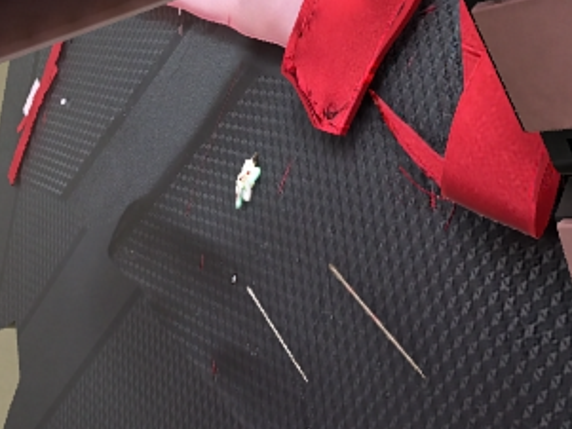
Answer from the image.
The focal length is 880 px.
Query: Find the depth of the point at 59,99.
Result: The camera is 50.3 centimetres from the point at 59,99.
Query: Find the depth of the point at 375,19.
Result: The camera is 27.9 centimetres from the point at 375,19.
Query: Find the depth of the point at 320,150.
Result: The camera is 30.7 centimetres from the point at 320,150.
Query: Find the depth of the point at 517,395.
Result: The camera is 22.6 centimetres from the point at 517,395.
